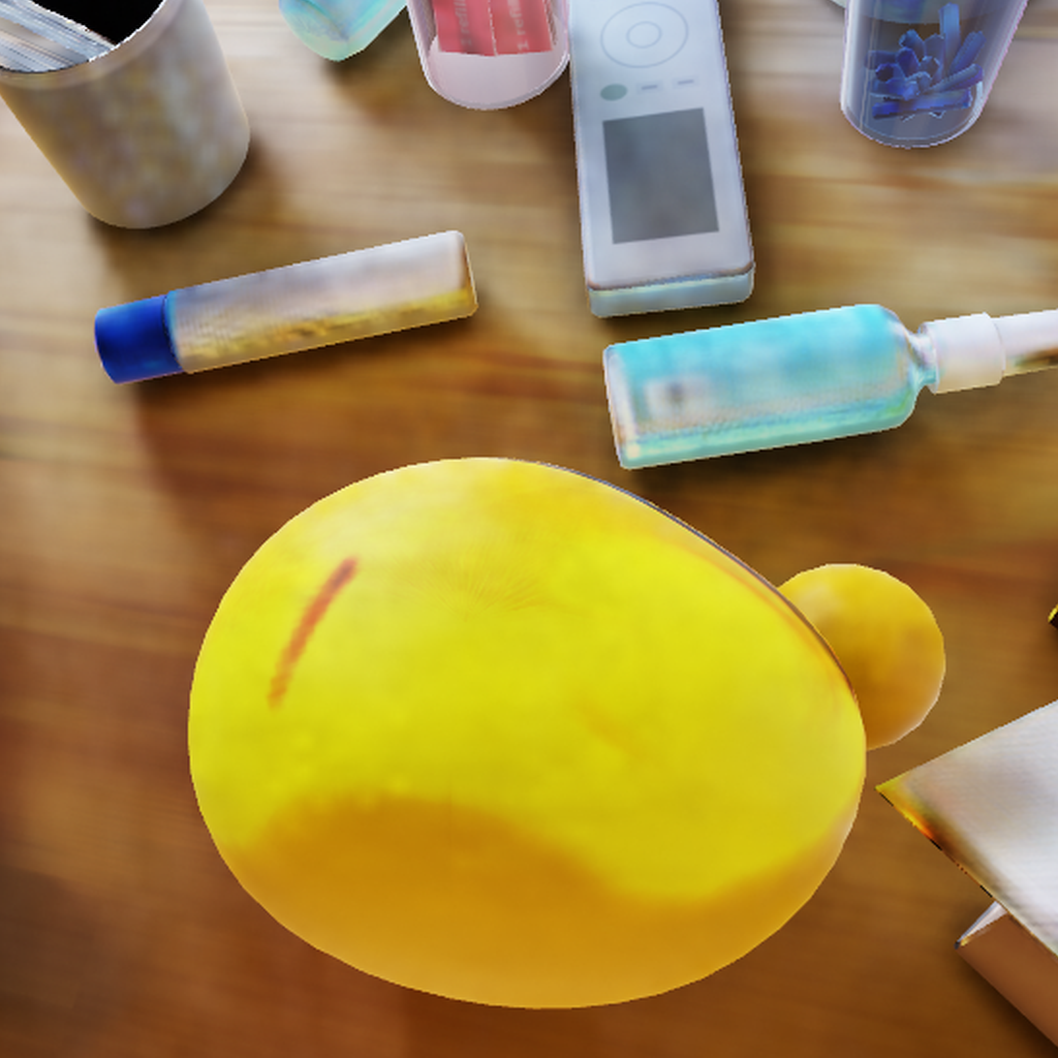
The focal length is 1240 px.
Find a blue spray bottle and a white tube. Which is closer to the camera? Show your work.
Blue spray bottle: pixel (768, 388), depth ~ 35.2 cm
White tube: pixel (314, 301), depth ~ 40.1 cm
Depths: 35.2 < 40.1
Closer to the camera: blue spray bottle
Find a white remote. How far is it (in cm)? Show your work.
Position in the image: (644, 185)
Endpoints: (575, 145), (735, 133)
Apparent size = sqrt((735 - 575)**2 + (145 - 133)**2) = 160 px
Actual size ~ 5.2 cm
Distance from the camera = focal length * actual size / apparent size = 1240 * 5.2 / 160 = 40.3 cm
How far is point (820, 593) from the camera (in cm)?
26.8
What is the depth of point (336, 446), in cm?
40.7
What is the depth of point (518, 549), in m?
0.226
